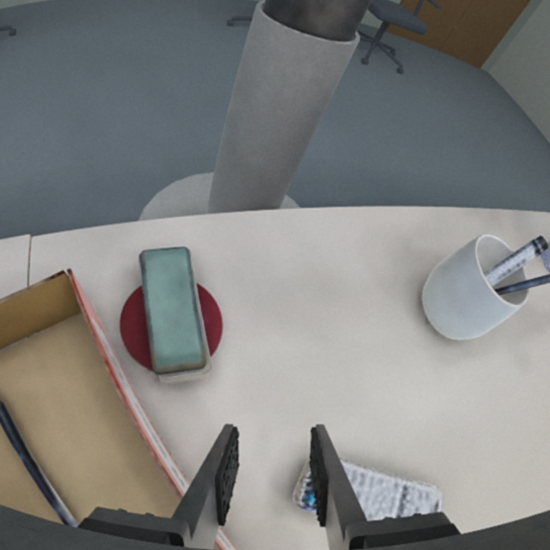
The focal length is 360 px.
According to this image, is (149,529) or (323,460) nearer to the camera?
(149,529)

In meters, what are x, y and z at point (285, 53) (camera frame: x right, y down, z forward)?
(0.012, -0.299, 0.430)

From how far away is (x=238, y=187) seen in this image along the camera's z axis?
66.6cm

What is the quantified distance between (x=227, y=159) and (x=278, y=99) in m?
0.176

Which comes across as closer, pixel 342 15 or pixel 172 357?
pixel 172 357

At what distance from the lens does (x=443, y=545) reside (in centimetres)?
5.6

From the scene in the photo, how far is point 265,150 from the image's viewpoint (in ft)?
1.906

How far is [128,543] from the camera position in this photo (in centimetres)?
5.8

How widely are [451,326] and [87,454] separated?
358mm

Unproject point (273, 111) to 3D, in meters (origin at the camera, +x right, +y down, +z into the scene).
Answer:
(-0.003, -0.247, 0.513)

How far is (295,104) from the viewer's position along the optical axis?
0.500m

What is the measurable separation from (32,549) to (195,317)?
0.755ft

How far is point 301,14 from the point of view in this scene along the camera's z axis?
1.264ft

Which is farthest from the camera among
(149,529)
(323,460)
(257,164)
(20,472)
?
(257,164)

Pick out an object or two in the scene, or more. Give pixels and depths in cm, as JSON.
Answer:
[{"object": "slim pen", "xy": [59, 510], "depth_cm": 19.3}, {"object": "green eraser", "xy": [177, 305], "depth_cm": 27.7}]

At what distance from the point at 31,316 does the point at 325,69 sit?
46.3 cm

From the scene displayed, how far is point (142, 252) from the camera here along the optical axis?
292mm

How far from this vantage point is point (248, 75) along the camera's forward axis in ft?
1.597
